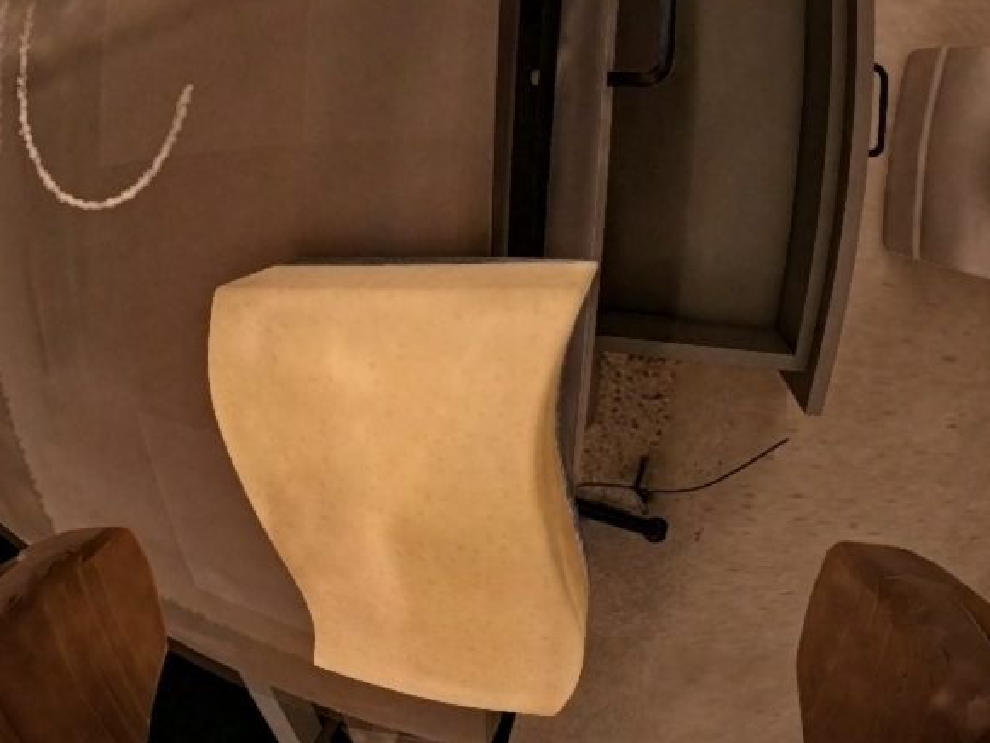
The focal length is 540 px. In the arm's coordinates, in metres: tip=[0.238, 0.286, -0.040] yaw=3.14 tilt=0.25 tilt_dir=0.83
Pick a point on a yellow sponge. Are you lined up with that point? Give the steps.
Yellow sponge: pixel (455, 508)
Where the gripper would land: (498, 527)
Gap right in the picture ≈ -0.008 m
Gap up in the picture ≈ 0.004 m
Picture right, in the arm's axes = (cos(yaw), sin(yaw)) = (cos(3.14), sin(3.14)) = (-1.000, 0.002)
Picture up, in the arm's axes = (-sin(yaw), cos(yaw)) = (-0.002, -1.000)
Move = gap right × picture right + gap up × picture up = -0.008 × (-1.000, 0.002) + 0.004 × (-0.002, -1.000) = (0.008, -0.004) m
Target = tip + move = (0.238, 0.286) + (0.008, -0.004) = (0.246, 0.282) m
Length of the move = √(0.008² + (-0.004)²) = 0.009 m
Lined up (within 0.02 m)? 0.009 < 0.02, so yes
